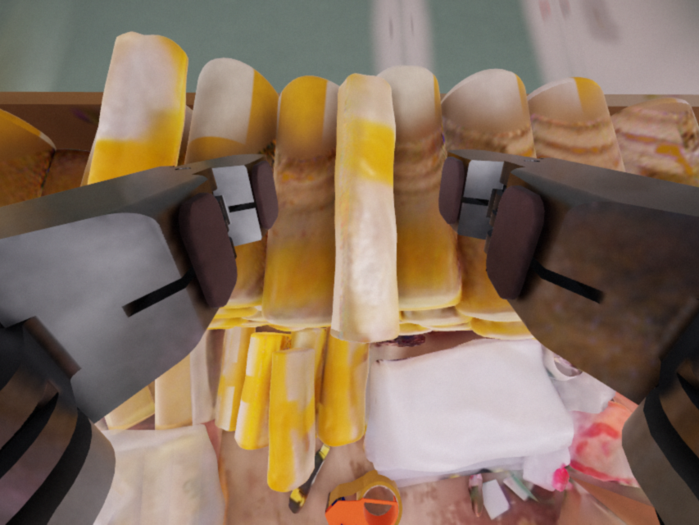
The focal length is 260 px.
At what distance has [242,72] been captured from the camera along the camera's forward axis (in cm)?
26.6

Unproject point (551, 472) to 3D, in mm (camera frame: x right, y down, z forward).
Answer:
(426, 441, 511)

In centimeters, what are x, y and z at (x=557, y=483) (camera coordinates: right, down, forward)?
(42.6, 45.1, 49.7)

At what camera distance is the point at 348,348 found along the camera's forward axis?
0.557 m

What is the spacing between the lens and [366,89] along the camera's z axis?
22.8cm

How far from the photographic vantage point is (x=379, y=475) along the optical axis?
55.4cm

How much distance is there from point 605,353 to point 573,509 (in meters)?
0.796

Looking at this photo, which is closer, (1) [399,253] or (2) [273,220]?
(2) [273,220]

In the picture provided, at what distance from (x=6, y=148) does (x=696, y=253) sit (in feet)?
1.628

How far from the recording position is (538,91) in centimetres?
25.9

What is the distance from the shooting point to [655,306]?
0.041m

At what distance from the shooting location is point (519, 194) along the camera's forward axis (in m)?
0.063

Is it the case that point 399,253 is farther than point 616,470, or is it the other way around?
point 616,470

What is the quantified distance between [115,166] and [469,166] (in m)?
0.241

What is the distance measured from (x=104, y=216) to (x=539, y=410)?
0.675 m

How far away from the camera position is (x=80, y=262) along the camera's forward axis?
44 millimetres

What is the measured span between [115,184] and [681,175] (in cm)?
40.4

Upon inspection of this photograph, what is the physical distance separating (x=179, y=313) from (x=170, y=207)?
24mm

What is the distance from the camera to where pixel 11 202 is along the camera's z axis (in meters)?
0.289

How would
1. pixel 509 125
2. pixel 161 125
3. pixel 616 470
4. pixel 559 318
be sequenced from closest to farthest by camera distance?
pixel 559 318
pixel 161 125
pixel 509 125
pixel 616 470

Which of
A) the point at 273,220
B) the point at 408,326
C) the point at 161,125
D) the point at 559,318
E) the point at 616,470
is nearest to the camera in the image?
the point at 559,318

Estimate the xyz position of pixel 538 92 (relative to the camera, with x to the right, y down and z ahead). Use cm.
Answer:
(20.0, -17.8, 25.9)

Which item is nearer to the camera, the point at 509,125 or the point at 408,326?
the point at 509,125
